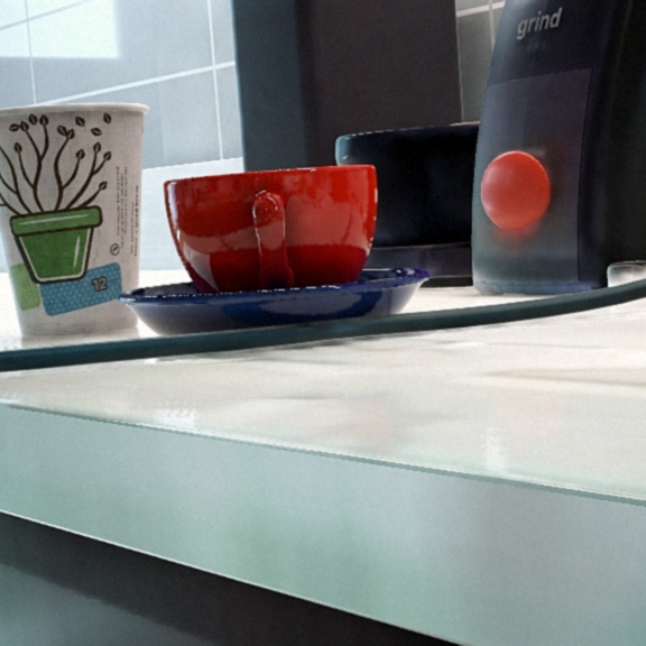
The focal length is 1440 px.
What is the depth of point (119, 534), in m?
0.41
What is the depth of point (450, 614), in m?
0.30
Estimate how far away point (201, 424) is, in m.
0.39
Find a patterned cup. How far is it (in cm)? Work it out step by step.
Pixel: (51, 159)
Edges: (58, 104), (73, 334)
Apparent size = √((73 - 58)² + (334 - 104)²) = 230 px
Physical size ≈ 11.3 cm
Distance from the camera = focal length · physical size / apparent size = 1440 · 11.3 / 230 = 70.7 cm
